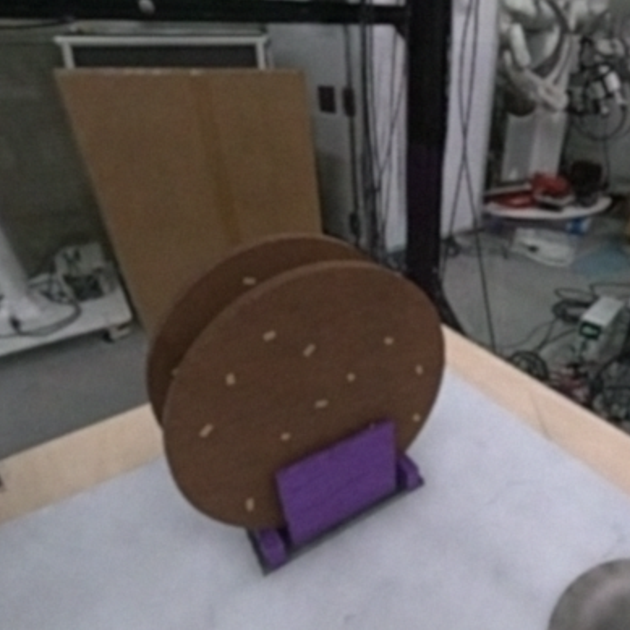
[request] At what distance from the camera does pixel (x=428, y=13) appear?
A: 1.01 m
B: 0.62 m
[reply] A
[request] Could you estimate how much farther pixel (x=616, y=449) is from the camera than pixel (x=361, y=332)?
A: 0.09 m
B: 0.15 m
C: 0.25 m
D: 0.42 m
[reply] A
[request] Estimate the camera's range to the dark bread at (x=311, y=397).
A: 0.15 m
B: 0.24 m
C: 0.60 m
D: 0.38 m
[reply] B
